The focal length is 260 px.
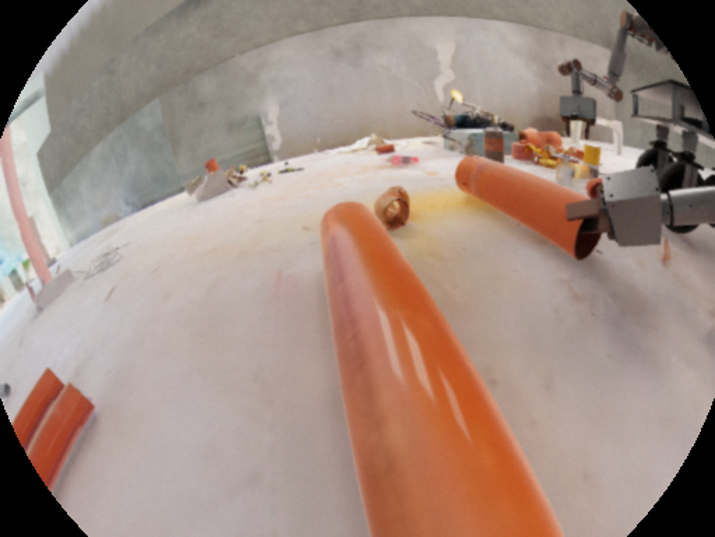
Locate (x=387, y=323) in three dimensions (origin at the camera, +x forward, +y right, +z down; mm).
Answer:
(186, 22, 40)

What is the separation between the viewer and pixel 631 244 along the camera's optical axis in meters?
0.248

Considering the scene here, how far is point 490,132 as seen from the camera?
2.052ft

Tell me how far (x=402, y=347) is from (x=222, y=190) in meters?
1.571

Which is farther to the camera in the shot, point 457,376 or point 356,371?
point 356,371

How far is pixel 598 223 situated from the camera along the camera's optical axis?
0.935 feet

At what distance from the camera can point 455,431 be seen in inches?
4.32

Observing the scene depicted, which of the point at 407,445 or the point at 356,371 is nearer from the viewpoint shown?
the point at 407,445

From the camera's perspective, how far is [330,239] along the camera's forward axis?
1.137ft

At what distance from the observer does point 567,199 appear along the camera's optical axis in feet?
1.075

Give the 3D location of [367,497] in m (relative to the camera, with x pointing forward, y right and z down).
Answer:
(0.107, 0.006, 0.127)

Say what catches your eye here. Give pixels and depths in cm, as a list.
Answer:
- long orange pipe (407, 430): 11.9 cm
- orange pipe segment (524, 204): 41.4 cm
- small pipe elbow (394, 217): 59.8 cm

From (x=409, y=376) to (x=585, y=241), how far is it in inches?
18.47

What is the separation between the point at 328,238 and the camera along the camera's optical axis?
1.162 feet

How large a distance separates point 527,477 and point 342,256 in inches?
10.24

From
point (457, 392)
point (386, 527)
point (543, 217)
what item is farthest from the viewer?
point (543, 217)

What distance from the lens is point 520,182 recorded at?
1.397 feet

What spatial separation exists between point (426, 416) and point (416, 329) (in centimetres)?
6.7
